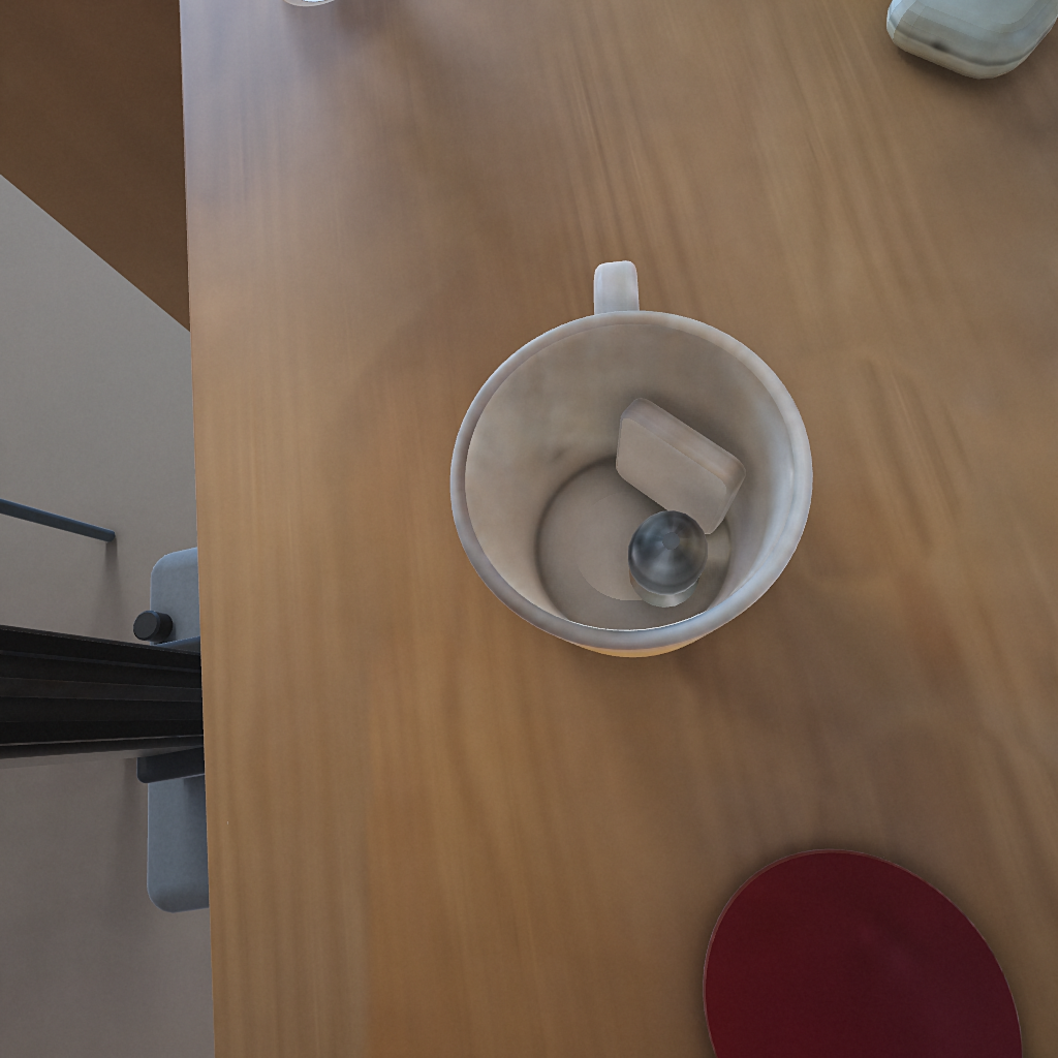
Exceeds 5 cm in width: the dark grey ball? Write 1 for yes and 0 for no. -> 0
Estimate depth: the dark grey ball. -> 19.2 cm
